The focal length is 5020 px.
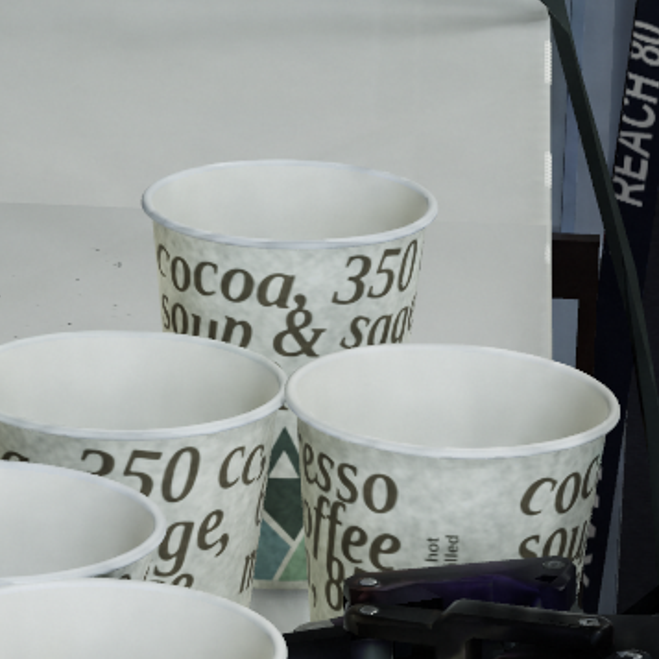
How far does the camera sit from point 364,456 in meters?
1.303

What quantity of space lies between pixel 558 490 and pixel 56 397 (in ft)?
0.499

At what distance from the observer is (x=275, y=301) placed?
1477mm

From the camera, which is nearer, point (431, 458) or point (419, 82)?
point (431, 458)

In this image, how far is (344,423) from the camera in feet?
4.481

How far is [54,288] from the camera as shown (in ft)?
5.900

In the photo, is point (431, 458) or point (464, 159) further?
point (464, 159)

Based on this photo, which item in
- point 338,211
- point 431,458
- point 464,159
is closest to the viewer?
point 431,458

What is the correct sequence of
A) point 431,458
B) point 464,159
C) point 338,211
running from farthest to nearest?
point 464,159 → point 338,211 → point 431,458

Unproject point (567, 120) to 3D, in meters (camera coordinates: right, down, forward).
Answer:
(0.136, -0.119, 2.863)

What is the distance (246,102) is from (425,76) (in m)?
0.089

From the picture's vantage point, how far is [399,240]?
148.6 cm

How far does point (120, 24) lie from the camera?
2.162m

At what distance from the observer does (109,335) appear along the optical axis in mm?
1380

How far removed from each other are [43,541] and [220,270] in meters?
0.219

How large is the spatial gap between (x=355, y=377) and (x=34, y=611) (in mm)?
197

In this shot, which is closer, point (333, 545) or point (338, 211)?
point (333, 545)

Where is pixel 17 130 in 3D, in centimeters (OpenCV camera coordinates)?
(-12.4, -7.9, 199.7)

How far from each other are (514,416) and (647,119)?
99.8 cm

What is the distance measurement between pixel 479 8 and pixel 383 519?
3.032ft

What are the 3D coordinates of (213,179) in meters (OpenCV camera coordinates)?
(-0.036, -0.046, 1.541)

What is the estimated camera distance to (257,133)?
2003 millimetres

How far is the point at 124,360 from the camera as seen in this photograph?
1.382 meters
